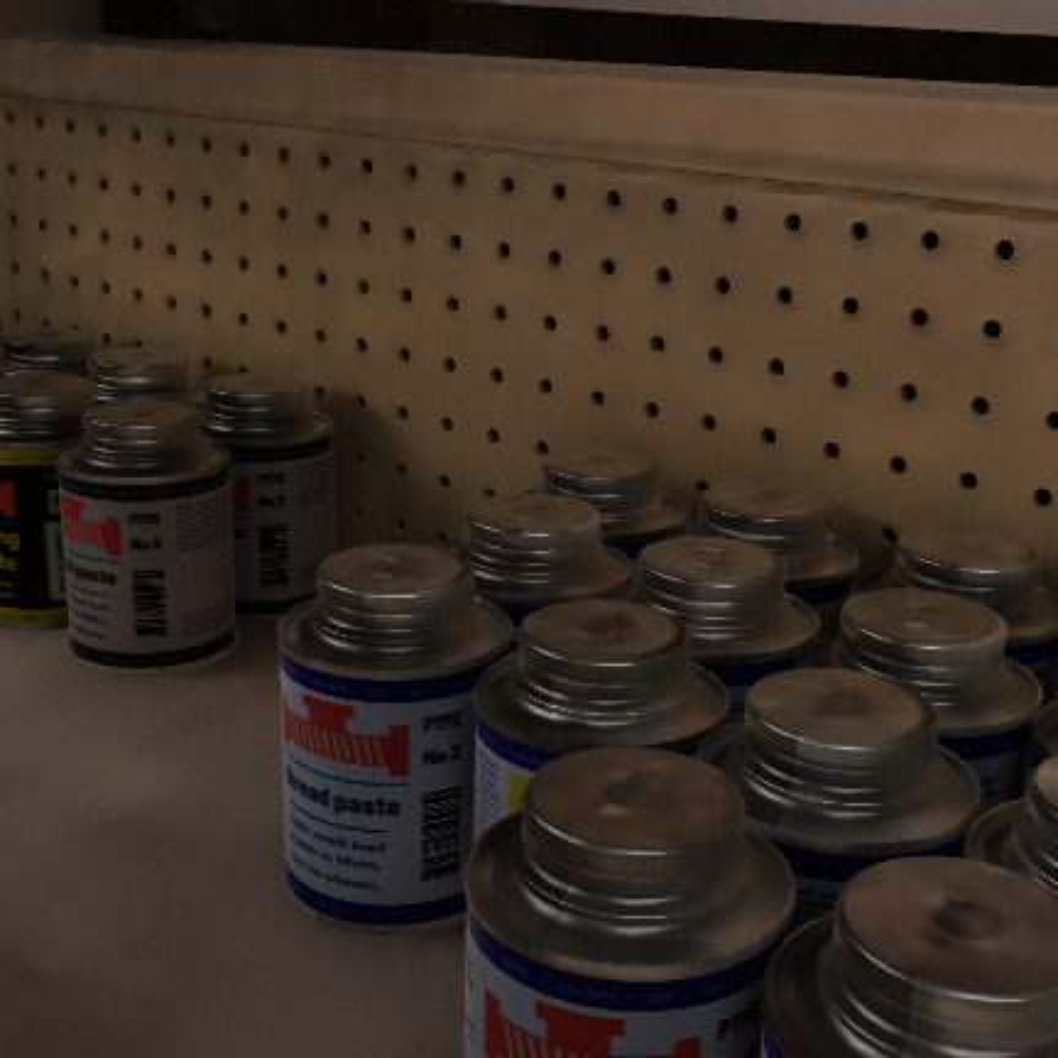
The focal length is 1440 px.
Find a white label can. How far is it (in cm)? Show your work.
Location: (167, 481)
Opposite edges: (141, 399), (149, 675)
Size in pixels = sqrt((149 - 141)**2 + (675 - 399)**2) = 276 px
True size ~ 10.9 cm
Distance from the camera = focal length * true size / size in pixels = 1440 * 10.9 / 276 = 56.9 cm
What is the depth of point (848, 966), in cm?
24.4
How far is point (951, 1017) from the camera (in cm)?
22.9
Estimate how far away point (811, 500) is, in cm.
48.8
